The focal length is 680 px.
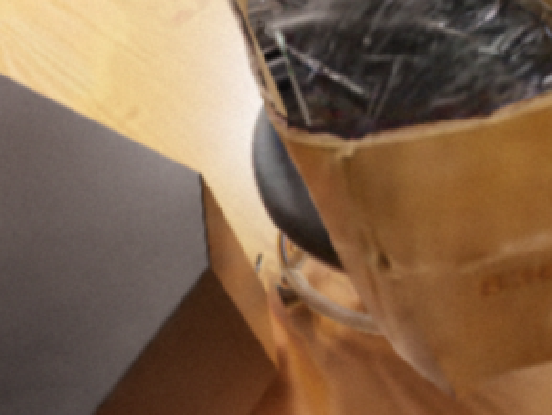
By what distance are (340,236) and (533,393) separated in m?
0.38

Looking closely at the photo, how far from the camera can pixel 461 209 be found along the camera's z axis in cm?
31.5

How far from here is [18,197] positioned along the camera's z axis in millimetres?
563

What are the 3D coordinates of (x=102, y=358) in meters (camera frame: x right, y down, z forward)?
(-0.118, 0.102, 0.459)

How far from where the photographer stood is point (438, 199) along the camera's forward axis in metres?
0.31

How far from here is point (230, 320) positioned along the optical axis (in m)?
0.53

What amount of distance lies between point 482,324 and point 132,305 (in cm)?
23.6

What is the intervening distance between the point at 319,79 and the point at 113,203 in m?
0.21

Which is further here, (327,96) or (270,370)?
(270,370)

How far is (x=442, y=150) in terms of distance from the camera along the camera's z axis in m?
0.29

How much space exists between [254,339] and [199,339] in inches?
3.31

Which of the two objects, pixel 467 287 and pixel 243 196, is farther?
pixel 243 196

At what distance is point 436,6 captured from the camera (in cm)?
43.7

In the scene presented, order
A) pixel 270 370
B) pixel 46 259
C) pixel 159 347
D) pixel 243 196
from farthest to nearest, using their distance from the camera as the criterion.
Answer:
1. pixel 243 196
2. pixel 270 370
3. pixel 46 259
4. pixel 159 347

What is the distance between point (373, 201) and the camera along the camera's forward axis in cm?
31.1

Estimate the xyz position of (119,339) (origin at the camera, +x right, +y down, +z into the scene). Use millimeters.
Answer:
(-107, 90, 464)

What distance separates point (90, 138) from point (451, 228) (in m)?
0.36

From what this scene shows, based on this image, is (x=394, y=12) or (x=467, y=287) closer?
(x=467, y=287)

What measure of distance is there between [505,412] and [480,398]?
2.4 cm

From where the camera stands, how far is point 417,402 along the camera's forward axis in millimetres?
643

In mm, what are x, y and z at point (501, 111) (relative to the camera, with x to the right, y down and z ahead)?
(91, -39, 278)

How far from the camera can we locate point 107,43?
106.2cm

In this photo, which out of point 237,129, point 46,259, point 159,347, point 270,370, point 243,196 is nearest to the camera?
point 159,347
